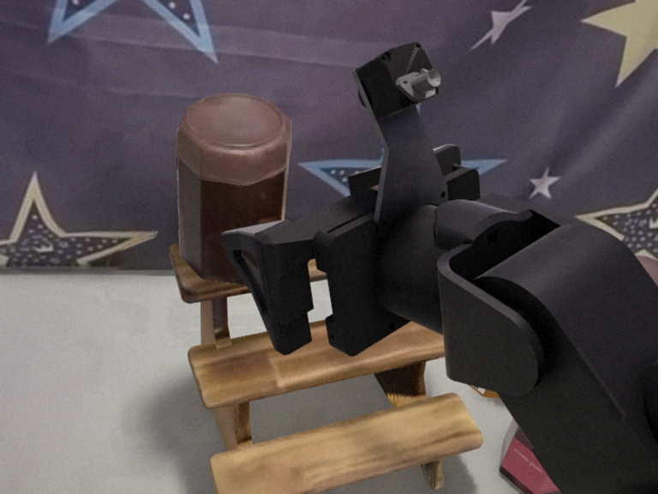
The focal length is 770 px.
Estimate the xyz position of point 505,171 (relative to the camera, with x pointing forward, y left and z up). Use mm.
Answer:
(733, -168, 72)

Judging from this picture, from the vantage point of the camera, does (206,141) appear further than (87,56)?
No

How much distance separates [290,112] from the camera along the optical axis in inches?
24.61

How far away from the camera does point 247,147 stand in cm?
44.8

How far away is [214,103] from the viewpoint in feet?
1.577

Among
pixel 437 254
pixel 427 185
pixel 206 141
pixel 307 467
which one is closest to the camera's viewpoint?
pixel 437 254

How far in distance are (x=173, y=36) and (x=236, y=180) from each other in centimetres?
16.8

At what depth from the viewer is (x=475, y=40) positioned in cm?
62.3

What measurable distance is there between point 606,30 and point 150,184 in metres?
0.402

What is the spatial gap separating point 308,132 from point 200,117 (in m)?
0.193

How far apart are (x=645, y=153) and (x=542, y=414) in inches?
19.44

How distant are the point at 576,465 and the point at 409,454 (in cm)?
25.6

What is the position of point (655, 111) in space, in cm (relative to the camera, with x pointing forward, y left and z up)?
(68.8, -29.2, 12.1)

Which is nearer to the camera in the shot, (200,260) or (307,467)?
(200,260)

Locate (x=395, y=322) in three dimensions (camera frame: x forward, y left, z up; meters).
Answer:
(0.386, -0.033, -0.038)

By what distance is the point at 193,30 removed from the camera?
0.563 metres

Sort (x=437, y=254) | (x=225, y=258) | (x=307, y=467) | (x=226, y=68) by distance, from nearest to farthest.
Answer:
(x=437, y=254), (x=225, y=258), (x=307, y=467), (x=226, y=68)

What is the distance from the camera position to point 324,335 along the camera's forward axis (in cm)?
56.1

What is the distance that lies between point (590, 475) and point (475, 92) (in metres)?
0.427

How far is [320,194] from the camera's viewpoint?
0.713 meters

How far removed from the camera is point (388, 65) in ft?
1.072

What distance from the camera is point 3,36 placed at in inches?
22.08

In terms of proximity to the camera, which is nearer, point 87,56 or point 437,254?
point 437,254
